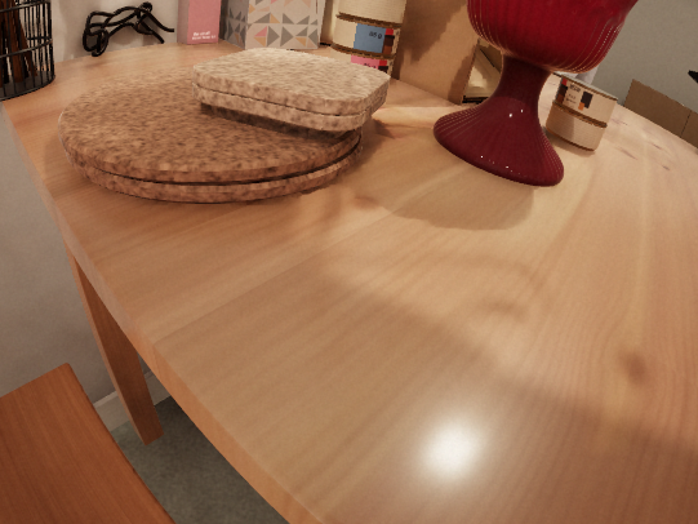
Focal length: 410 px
* **farther of the cork coasters @ (354, 90) and the spot at pixel (448, 283):** The cork coasters @ (354, 90)
* **the can @ (355, 0) distance from viewpoint:** 33.1 centimetres
* **straight-line distance the cork mat @ (107, 138) to the wire caddy @ (45, 79):** 23.2 centimetres
* **the wire caddy @ (45, 79) camera range:** 28.5 centimetres
* **sensor-to-cork mat @ (107, 138) distance:** 16.9 centimetres
* **the spot at pixel (288, 23) distance from viewpoint:** 46.0 centimetres
* **further back: the spot at pixel (484, 140) or the spot at pixel (155, 429):** The spot at pixel (155, 429)
